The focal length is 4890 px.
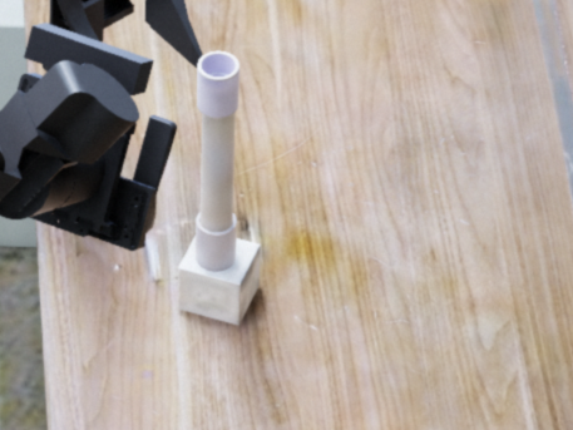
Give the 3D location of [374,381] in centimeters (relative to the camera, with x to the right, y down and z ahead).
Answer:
(7.2, 13.7, 402.0)

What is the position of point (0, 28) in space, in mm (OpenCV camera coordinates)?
(-299, -196, 5115)

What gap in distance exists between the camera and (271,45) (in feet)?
14.127

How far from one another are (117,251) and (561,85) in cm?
43.9

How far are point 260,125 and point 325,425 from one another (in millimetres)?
356

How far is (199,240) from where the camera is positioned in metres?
4.017

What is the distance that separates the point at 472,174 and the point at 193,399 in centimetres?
35.8

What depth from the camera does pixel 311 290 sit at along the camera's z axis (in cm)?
409.3

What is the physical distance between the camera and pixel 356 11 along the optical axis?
170.87 inches

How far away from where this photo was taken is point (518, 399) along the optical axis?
401.0cm

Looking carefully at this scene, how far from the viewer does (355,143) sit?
166.15 inches

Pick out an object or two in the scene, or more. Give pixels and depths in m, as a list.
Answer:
- white connector (213, 65): 3.911 m
- white cube (210, 290): 4.043 m

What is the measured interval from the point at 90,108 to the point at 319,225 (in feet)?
2.176

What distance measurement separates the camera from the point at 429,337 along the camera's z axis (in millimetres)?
4057

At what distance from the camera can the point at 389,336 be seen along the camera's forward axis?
13.310ft
